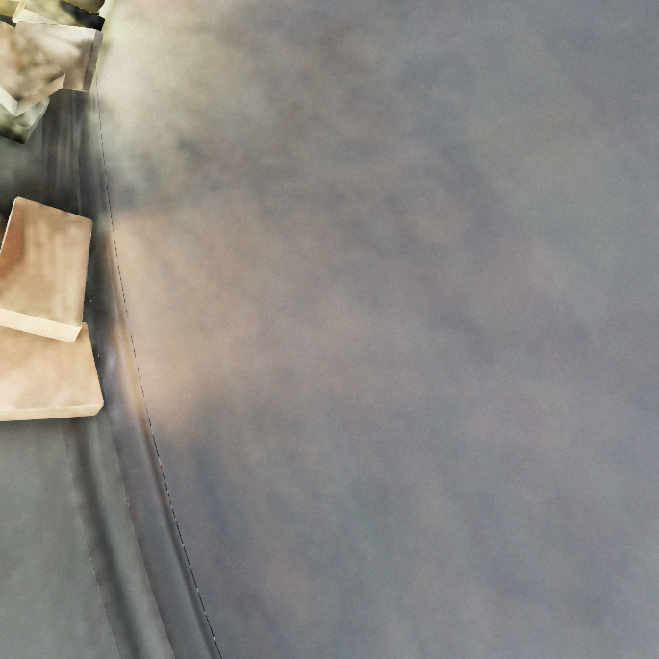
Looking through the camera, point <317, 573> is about 74 millimetres away.
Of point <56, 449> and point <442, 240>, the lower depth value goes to point <442, 240>.
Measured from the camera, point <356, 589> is 69 millimetres away.
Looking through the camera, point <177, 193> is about 110 millimetres away.
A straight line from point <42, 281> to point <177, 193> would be 47 millimetres long.
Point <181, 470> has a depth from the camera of 104 millimetres.
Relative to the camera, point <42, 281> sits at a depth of 120 millimetres.
